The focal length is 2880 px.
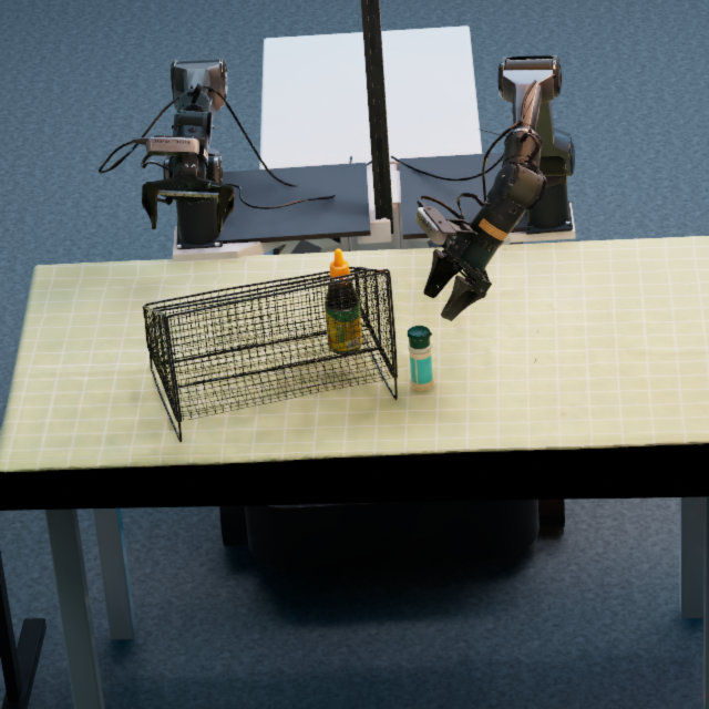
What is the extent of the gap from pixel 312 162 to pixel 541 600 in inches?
35.79

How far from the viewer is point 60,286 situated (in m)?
4.882

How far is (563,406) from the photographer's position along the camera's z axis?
14.727 feet

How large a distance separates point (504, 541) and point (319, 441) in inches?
37.06

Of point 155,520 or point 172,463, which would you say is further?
point 155,520

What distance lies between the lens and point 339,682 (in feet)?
16.829

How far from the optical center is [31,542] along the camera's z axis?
5541 millimetres

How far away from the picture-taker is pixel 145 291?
190.93 inches

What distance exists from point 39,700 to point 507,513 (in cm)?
91.4

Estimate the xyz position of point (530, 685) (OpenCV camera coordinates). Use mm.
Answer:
(310, 585, 5092)

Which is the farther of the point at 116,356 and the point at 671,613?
the point at 671,613

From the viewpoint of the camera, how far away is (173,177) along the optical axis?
476.7cm

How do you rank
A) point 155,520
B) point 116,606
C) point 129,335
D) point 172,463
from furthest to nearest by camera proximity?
1. point 155,520
2. point 116,606
3. point 129,335
4. point 172,463

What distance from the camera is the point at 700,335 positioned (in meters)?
4.631

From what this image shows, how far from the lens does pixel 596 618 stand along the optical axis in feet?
17.182

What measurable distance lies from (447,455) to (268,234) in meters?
0.711

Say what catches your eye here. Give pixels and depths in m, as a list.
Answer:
- small seasoning bottle (425, 373): 4.531 m
- black wire rack (172, 387): 4.443 m

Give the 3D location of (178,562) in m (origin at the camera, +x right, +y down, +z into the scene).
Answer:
(-0.333, 0.394, 5.458)
